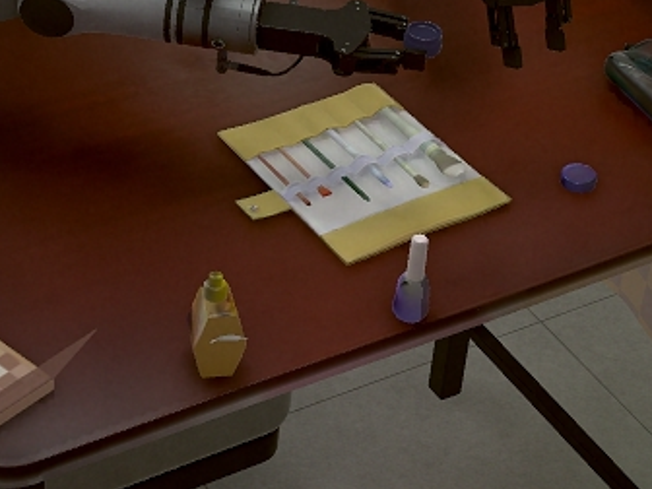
I want to know how far the purple nail polish bottle at pixel x=406, y=299 is from the camera. [feet]
=> 5.5
What depth does the camera see the small purple jar at pixel x=416, y=39 at? [feet]
=> 5.6
which one closer to camera, pixel x=293, y=148 or the gold perfume bottle at pixel x=204, y=315?
=> gold perfume bottle at pixel x=204, y=315
Please determine how far apart the purple nail polish bottle at pixel x=406, y=299 and the gold perfume bottle at pixel x=204, y=315 are. [feet]
=> 0.6
In this picture, how far from the camera is pixel x=99, y=12? [feet]
=> 5.6
Estimate the real-world distance between pixel x=243, y=160 and the small purple jar at pixel x=416, y=39. [feet]
=> 0.8
does the camera sit more than 10ft from pixel x=489, y=2
=> no
is the camera less than 2ft away from pixel x=369, y=220
=> no
